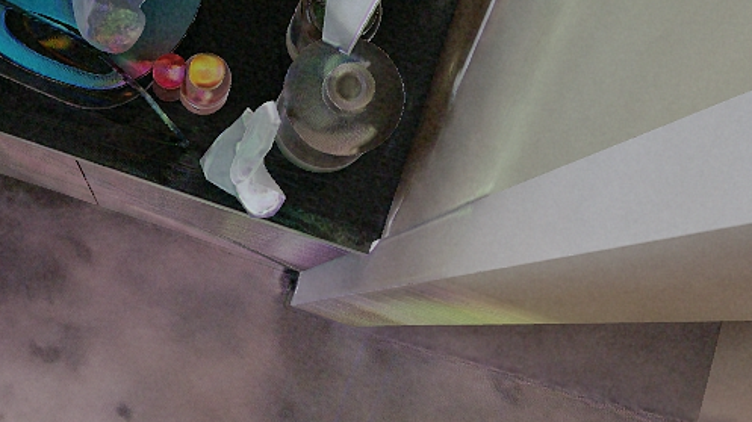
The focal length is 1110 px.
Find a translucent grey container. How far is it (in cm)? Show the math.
Pixel: (365, 105)
Edges: (282, 96), (403, 96)
Size in pixels = 403 − 282 = 121 px
True size ≈ 14.9 cm
Distance = focal length × true size / size in pixels = 1110 × 14.9 / 121 = 136.7 cm
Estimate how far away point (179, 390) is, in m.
2.23
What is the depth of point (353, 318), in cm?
205.8
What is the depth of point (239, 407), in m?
2.24
